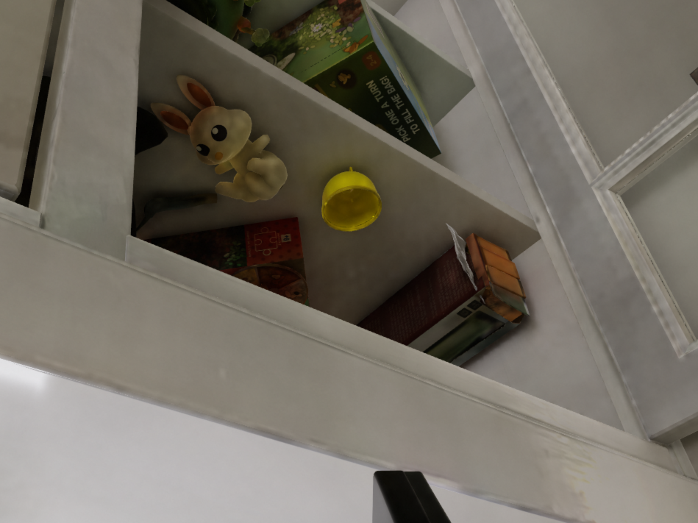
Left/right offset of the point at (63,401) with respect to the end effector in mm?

106 to the left

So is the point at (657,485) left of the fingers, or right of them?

right

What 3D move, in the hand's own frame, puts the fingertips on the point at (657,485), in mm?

255 to the right / 136 down / 320 forward

